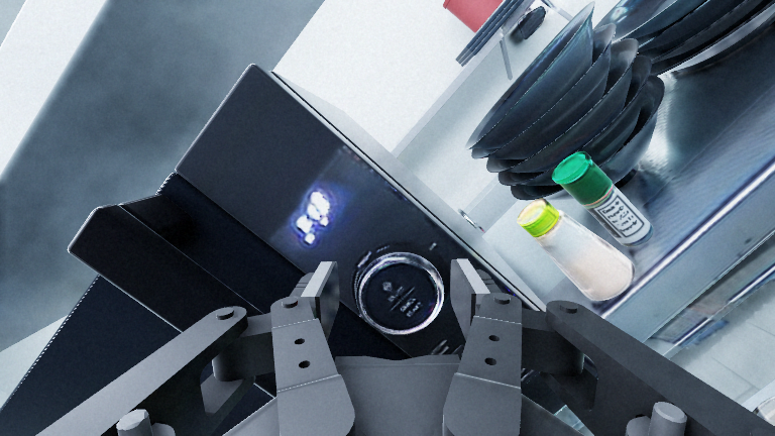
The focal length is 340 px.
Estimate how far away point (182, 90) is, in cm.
32.3
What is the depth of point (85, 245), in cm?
13.7
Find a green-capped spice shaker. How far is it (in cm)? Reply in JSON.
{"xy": [614, 216], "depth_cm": 25.7}
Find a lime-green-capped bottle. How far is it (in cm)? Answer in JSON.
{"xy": [583, 262], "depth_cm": 24.4}
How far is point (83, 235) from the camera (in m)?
0.14
